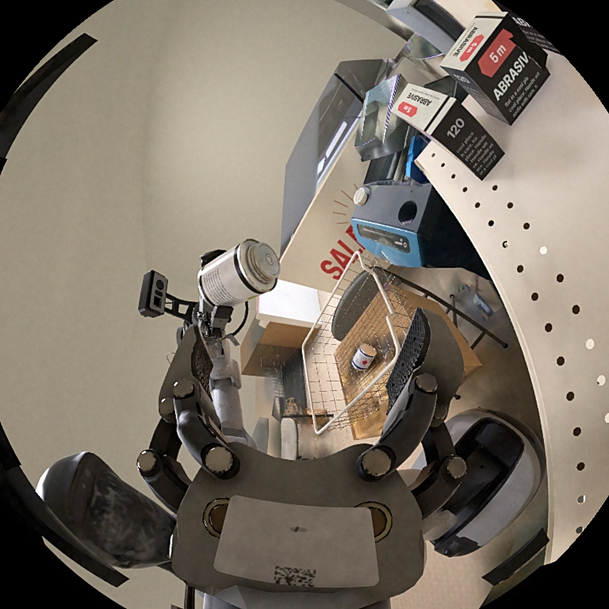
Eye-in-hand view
Distance (the black white abrasive box at column 484, row 90, the cardboard box at column 369, row 374) (m): 0.91
farther from viewpoint the black white abrasive box at column 484, row 90 vs the surface at column 466, row 88: surface at column 466, row 88
the surface at column 288, row 482 or the cardboard box at column 369, row 374 farther away: cardboard box at column 369, row 374
sensor-to-white wire basket at column 324, row 427 distance (m): 0.80
